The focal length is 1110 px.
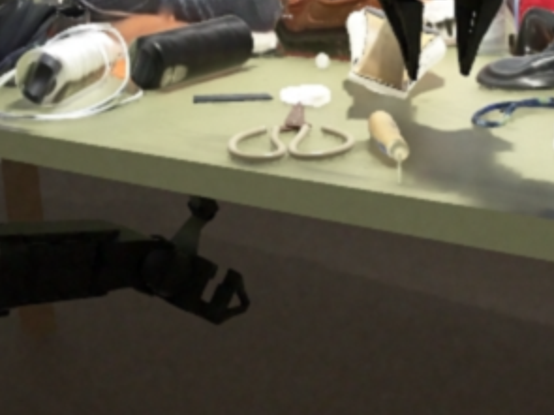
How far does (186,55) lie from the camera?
1228 millimetres

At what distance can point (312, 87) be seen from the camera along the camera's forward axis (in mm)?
1148

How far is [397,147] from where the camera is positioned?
902 mm

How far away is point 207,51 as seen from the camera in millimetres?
1257

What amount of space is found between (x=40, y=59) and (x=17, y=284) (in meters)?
0.235

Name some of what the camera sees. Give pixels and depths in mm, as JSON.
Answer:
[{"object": "black shoe", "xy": [538, 74], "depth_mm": 1140}]

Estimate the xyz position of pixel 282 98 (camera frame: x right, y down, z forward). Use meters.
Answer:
(0.006, -0.113, 1.148)

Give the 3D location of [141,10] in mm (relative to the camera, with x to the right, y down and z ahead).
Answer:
(-167, -244, 1376)

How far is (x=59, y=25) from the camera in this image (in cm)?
131.7

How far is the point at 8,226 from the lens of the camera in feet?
3.771

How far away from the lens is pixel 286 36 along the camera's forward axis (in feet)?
4.539

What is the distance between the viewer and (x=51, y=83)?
116.2 cm
